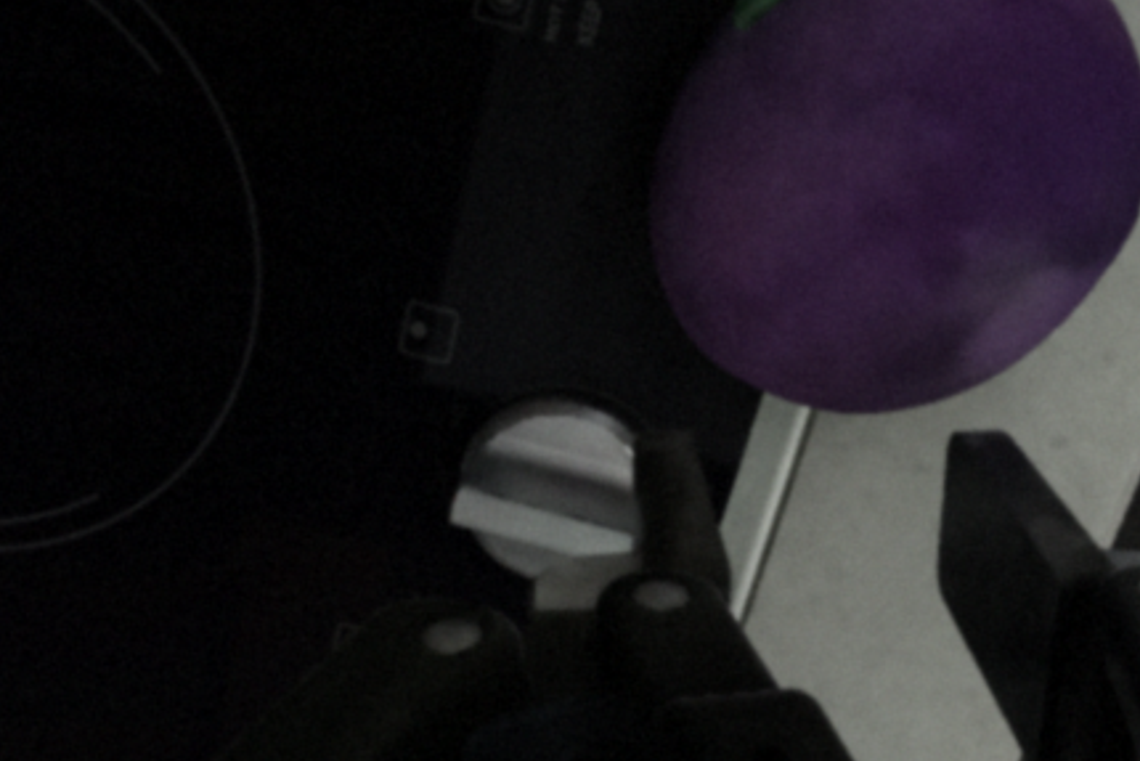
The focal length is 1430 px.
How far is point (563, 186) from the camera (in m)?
0.275
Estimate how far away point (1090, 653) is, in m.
0.129
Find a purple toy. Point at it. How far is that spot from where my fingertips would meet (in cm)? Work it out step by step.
Where the fingertips would meet: at (813, 502), depth ≈ 17.2 cm
Purple toy: at (976, 181), depth ≈ 20.3 cm
Forward = object depth - fingertip depth = 20.3 - 17.2 = 3.1 cm
Right of the fingertips ≈ 2.8 cm
Down from the fingertips ≈ -4.1 cm
Distance = √(forward² + right² + down²) = √(3.1² + 2.8² + (-4.1)²) = 5.9 cm
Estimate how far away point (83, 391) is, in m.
0.299
